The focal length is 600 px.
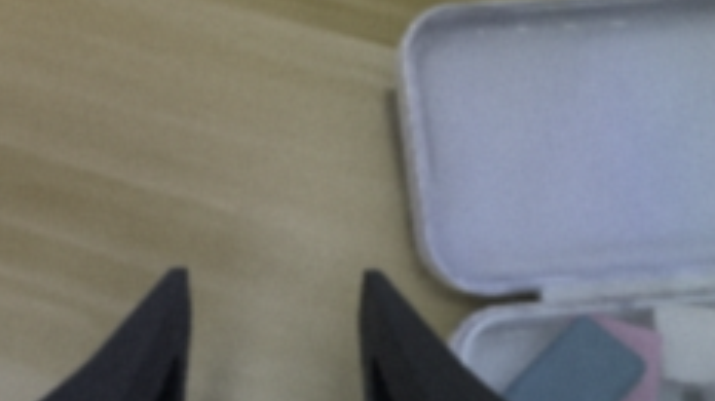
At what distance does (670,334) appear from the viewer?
19.1 cm

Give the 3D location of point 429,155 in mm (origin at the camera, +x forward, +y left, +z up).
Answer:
(204, -22, 16)

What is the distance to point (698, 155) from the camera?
0.22m

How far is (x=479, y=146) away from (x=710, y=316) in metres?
0.08

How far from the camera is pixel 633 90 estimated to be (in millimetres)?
215

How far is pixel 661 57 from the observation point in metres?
0.22

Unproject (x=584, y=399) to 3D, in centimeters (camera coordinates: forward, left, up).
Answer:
(16.6, -5.4, -4.7)

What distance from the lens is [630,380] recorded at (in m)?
0.17

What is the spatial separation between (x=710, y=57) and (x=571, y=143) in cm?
5.7

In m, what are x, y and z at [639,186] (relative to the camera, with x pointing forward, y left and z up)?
(0.213, -0.089, 0.007)

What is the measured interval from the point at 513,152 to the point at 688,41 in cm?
7.3

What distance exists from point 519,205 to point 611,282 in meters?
0.03

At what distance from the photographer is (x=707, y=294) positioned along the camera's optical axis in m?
0.20

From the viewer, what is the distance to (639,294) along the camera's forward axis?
196 millimetres

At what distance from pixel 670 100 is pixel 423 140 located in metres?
0.08

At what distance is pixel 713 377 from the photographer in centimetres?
18.9

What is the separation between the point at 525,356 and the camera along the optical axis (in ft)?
0.64
